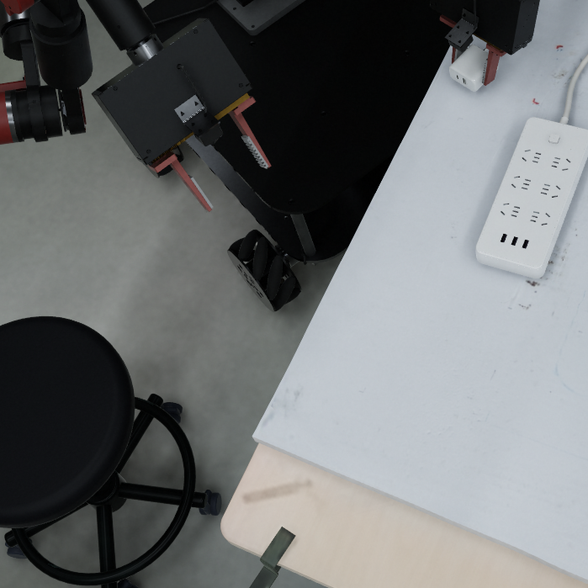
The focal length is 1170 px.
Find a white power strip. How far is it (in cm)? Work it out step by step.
Position in the image: (553, 182)
Endpoints: (501, 181), (568, 207)
Apparent span = sqrt((568 - 501)^2 + (207 - 181)^2) = 72 px
True span: about 8.9 cm
Depth = focal length * true span / apparent span = 1170 * 8.9 / 72 = 144.6 cm
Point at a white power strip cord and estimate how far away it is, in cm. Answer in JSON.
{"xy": [567, 112], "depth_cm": 153.5}
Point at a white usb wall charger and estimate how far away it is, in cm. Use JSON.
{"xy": [460, 70], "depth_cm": 157.9}
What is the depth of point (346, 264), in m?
1.50
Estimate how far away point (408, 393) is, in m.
1.40
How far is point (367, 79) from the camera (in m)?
2.05
